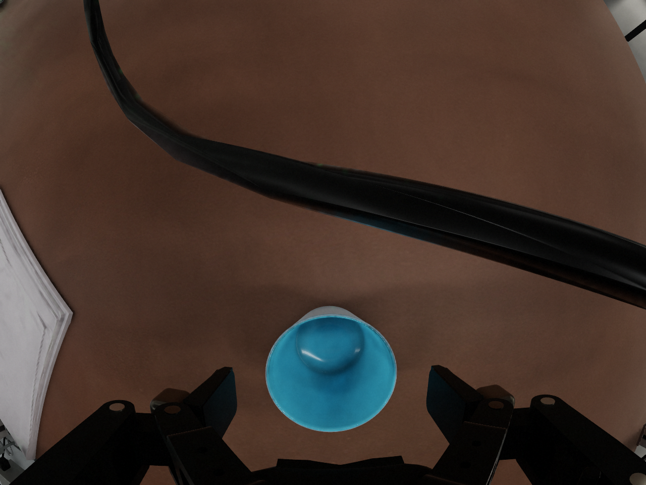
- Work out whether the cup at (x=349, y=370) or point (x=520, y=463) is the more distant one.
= cup at (x=349, y=370)
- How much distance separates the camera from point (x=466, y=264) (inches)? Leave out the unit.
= 9.3
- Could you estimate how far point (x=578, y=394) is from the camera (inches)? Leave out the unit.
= 8.9
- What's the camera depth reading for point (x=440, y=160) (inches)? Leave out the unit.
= 9.5
